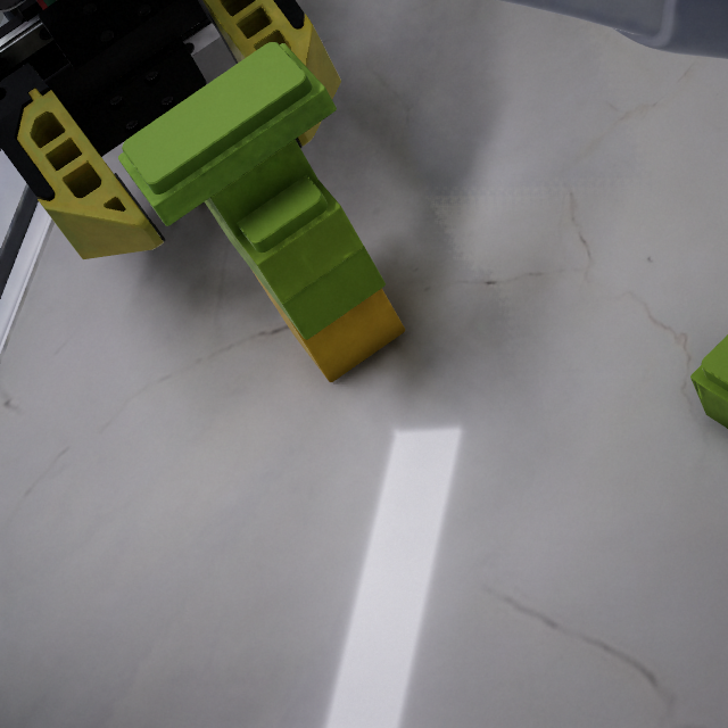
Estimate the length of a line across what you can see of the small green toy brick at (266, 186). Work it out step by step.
True span ≈ 3.2 cm
Opposite edges: (222, 218), (306, 159)
Span in the image = √((306 - 222)² + (218 - 159)²) = 103 px
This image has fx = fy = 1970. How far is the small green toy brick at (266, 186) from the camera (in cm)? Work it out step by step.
Distance from the camera = focal length × true span / span in the image = 1970 × 3.2 / 103 = 61.2 cm
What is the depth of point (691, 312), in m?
0.628
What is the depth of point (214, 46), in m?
0.812
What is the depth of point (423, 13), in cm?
77.3
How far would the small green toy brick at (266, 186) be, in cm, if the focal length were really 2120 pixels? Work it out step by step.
Distance from the camera = focal length × true span / span in the image = 2120 × 3.2 / 103 = 65.9 cm
